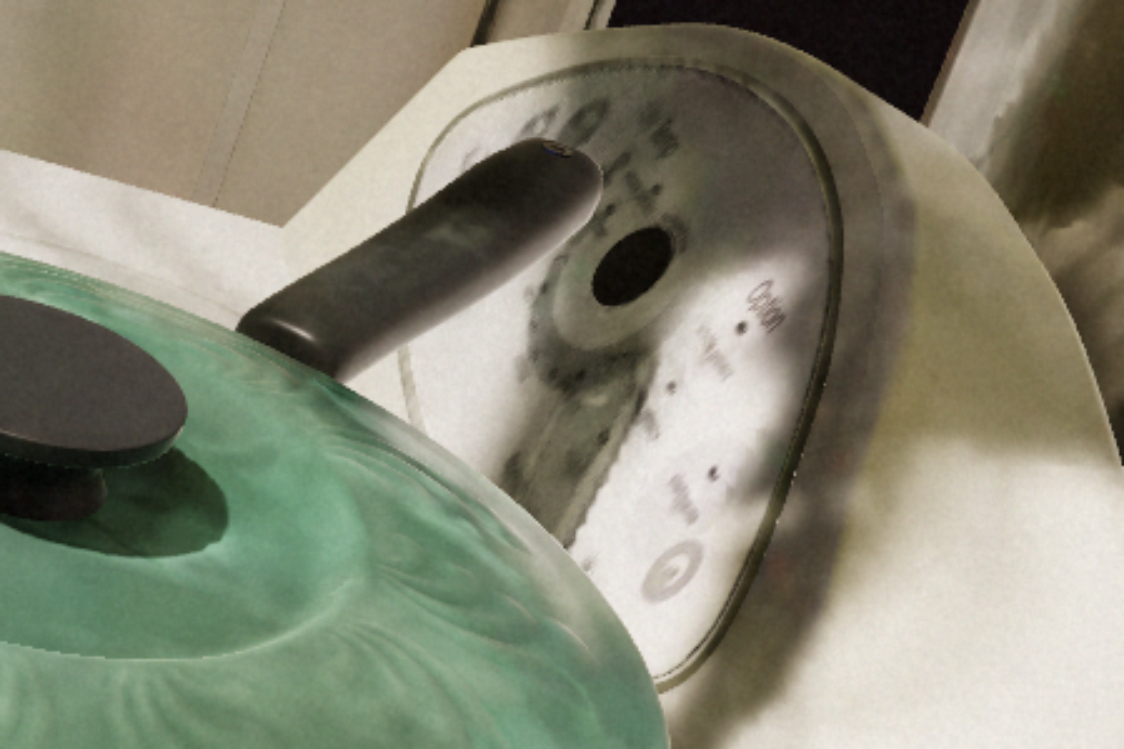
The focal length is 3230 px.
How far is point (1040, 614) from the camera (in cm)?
69.4
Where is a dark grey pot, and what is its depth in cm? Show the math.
Location: (466, 239)
Opposite edges: (398, 217), (459, 312)
Size in the image = √((459 − 398)² + (312 − 217)²) = 113 px
Physical size ≈ 2.5 cm
Distance from the camera = focal length × physical size / size in the image = 3230 × 2.5 / 113 = 71.5 cm
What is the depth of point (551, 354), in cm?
85.1
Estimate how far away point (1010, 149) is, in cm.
135.5
